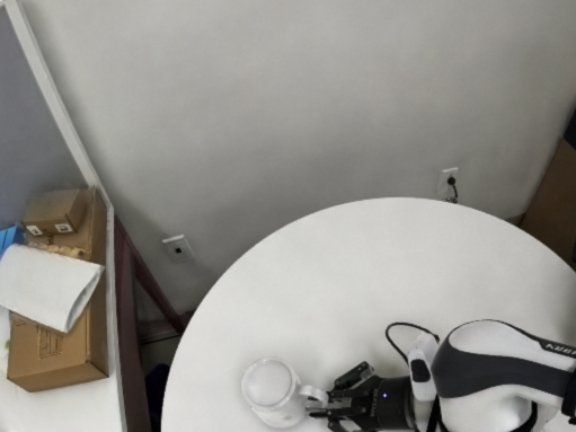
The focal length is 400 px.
1. Say the depth of the white mug seen at x=285, y=398. Measure in inches. Return JSON.
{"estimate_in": 19.3}
2. Could you check which is nearer to the camera, the surface at x=550, y=143 or the large brown cardboard box seen at x=36, y=346? Return JSON.
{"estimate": "large brown cardboard box seen at x=36, y=346"}
3. Compute the depth difference, the surface at x=238, y=7 minus the surface at x=345, y=413. Measure in inches. Return JSON.
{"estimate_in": 8.8}
4. Between the white envelope seen at x=50, y=297 and the surface at x=470, y=262, what's the distance, in inches? Return JSON.
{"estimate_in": 32.3}
5. Compare the depth of the surface at x=575, y=328 and the surface at x=159, y=324. Which is farther? Return JSON.
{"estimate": "surface at x=159, y=324"}
6. What's the distance to the surface at x=470, y=262 from the camera position, in inches? Return JSON.
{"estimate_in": 29.5}
